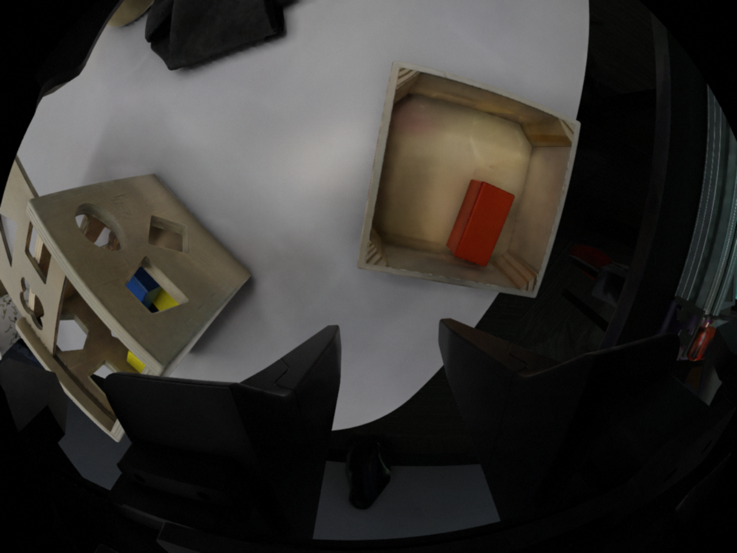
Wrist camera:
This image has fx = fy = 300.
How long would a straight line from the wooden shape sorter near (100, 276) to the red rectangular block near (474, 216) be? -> The straight-line distance between the wooden shape sorter near (100, 276) and the red rectangular block near (474, 216) is 244 mm.
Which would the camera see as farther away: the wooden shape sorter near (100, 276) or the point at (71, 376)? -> Of the pair the wooden shape sorter near (100, 276) and the point at (71, 376), the one farther out is the point at (71, 376).
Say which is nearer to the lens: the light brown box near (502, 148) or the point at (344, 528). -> Of the light brown box near (502, 148) and the point at (344, 528), nearest the camera position is the light brown box near (502, 148).
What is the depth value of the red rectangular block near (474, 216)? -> In this image, the depth of the red rectangular block near (474, 216) is roughly 207 mm.
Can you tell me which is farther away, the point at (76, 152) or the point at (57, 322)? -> In this photo, of the point at (76, 152) and the point at (57, 322), the more distant one is the point at (76, 152).
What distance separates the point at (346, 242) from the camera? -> Looking through the camera, the point at (346, 242) is about 249 mm away.
